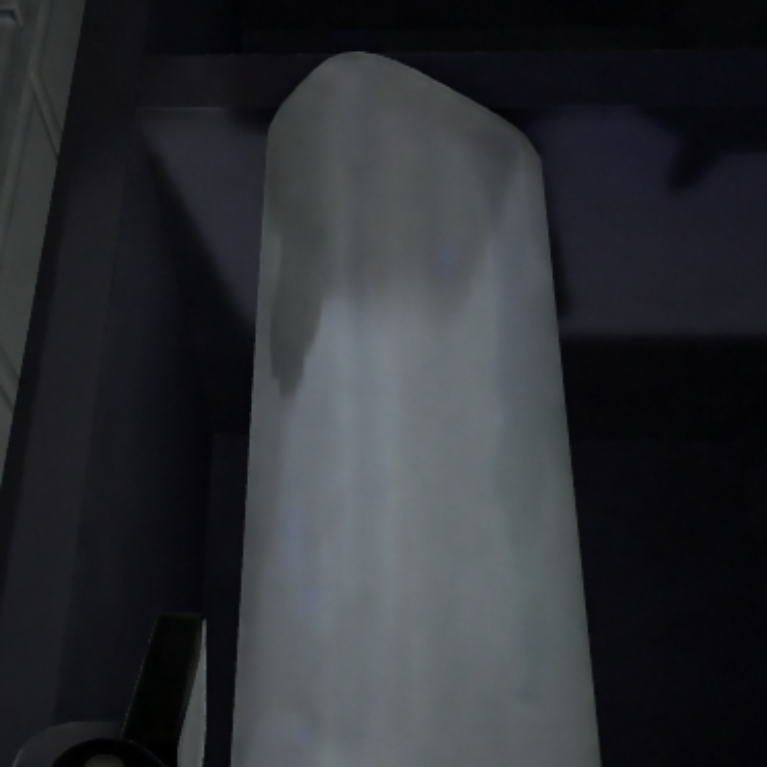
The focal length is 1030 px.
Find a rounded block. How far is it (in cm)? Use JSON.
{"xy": [479, 656], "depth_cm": 19.2}
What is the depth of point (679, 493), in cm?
43.1
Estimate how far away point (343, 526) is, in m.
0.192
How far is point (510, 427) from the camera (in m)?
0.221
